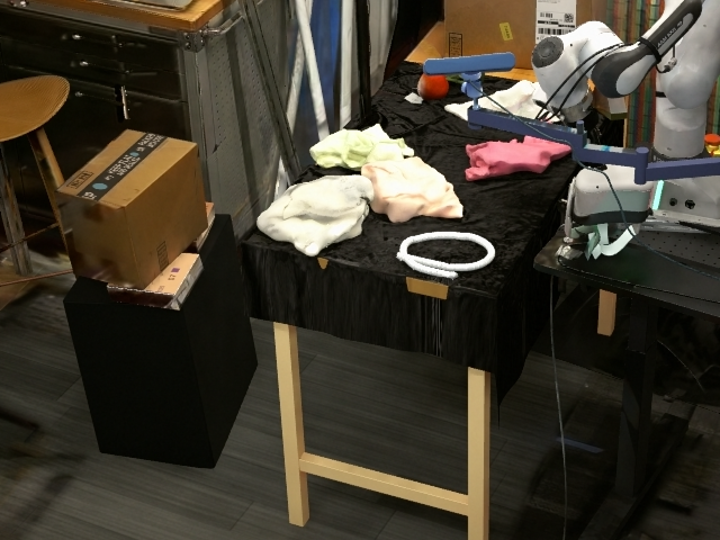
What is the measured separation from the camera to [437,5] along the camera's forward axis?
4.822 meters

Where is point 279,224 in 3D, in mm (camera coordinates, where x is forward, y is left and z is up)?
(3758, 179, 102)

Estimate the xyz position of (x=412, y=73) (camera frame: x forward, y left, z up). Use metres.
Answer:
(4.420, -0.137, 0.515)

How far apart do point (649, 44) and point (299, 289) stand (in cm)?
100.3

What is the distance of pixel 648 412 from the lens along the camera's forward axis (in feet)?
13.637

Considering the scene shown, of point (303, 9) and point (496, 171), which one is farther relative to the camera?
point (303, 9)

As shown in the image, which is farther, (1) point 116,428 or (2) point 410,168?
(1) point 116,428

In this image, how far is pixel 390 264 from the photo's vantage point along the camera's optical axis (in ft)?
12.102

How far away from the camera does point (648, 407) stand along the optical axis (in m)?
4.145

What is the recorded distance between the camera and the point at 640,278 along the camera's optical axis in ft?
11.882

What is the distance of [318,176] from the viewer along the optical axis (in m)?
4.005

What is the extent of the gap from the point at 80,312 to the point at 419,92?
1.033m

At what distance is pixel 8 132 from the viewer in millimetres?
4483

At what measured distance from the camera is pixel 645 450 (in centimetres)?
422.6

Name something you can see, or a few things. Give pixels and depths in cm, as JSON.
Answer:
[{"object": "flat box", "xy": [168, 290], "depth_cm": 421.1}, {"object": "cream towel", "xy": [323, 223], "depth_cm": 375.7}, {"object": "pink clothing", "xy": [538, 152], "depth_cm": 395.5}, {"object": "pale green clothing", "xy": [358, 150], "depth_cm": 400.6}, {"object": "closed cardboard box", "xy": [128, 212], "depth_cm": 409.1}]

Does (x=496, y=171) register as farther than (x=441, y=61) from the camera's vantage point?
Yes

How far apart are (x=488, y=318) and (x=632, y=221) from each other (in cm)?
37.0

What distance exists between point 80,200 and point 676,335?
71.92 inches
